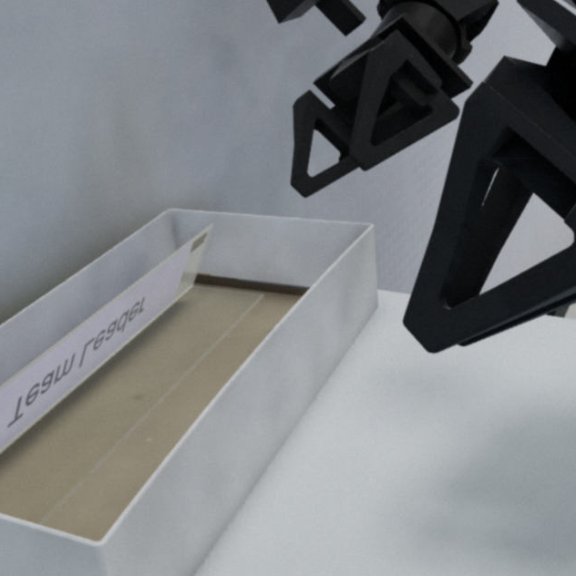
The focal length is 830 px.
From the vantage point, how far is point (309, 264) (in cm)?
51.9

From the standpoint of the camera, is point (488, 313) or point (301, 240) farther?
point (301, 240)

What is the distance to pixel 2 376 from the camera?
0.417m

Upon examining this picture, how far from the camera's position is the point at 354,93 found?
0.556m

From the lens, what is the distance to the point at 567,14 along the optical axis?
214 mm

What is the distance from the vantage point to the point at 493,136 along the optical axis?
238 mm

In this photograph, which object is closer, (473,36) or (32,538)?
(32,538)

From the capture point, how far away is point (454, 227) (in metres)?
0.254

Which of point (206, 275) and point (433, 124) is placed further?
point (206, 275)

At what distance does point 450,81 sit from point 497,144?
316 mm

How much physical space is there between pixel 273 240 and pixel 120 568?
0.903ft

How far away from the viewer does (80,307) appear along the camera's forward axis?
0.469m

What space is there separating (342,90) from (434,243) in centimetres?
32.2

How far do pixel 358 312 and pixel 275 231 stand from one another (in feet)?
0.260

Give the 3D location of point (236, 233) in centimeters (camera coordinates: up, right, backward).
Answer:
(3.5, -3.3, -53.1)

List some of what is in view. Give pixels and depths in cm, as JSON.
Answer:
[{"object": "name plate", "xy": [14, 440], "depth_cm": 41.1}]

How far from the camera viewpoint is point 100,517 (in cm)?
35.9

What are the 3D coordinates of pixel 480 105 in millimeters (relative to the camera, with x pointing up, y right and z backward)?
(53, 56, -238)
